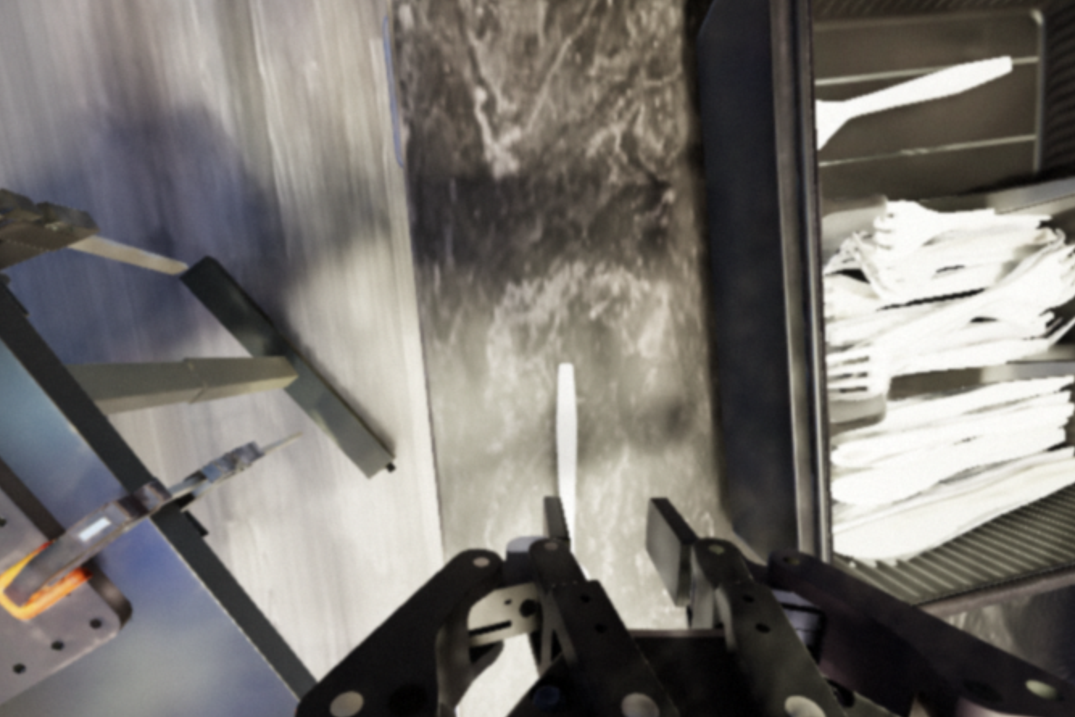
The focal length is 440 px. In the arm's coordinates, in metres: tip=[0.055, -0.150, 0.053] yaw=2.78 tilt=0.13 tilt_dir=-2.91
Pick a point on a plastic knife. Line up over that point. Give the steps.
Plastic knife: at (953, 432)
Where the gripper would land: (567, 475)
Offset right in the image ≈ 0.196 m
Offset up in the image ≈ 0.025 m
Image right, in the arm's axes = (cos(yaw), sin(yaw)) = (cos(2.78), sin(2.78)) = (-0.935, 0.354)
Image up, in the arm's axes = (-sin(yaw), cos(yaw)) = (-0.354, -0.935)
Move = offset right × image right + offset up × image up = 0.196 × (-0.935, 0.354) + 0.025 × (-0.354, -0.935) = (-0.192, 0.046) m
Goal = tip + move = (0.055, -0.150) + (-0.192, 0.046) = (-0.137, -0.104) m
Length of the move = √((-0.192)² + 0.046²) = 0.197 m
Already lined up (within 0.02 m)? 0.197 ≥ 0.02, so no
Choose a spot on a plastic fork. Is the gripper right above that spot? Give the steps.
Plastic fork: at (924, 261)
Where the gripper would land: (567, 475)
Offset right in the image ≈ 0.168 m
Offset up in the image ≈ 0.110 m
Image right, in the arm's axes = (cos(yaw), sin(yaw)) = (cos(2.78), sin(2.78)) = (-0.935, 0.354)
Image up, in the arm's axes = (-sin(yaw), cos(yaw)) = (-0.354, -0.935)
Move = offset right × image right + offset up × image up = 0.168 × (-0.935, 0.354) + 0.110 × (-0.354, -0.935) = (-0.196, -0.043) m
Goal = tip + move = (0.055, -0.150) + (-0.196, -0.043) = (-0.141, -0.193) m
Length of the move = √((-0.196)² + (-0.043)²) = 0.201 m
Lined up (within 0.02 m)? 0.201 ≥ 0.02, so no
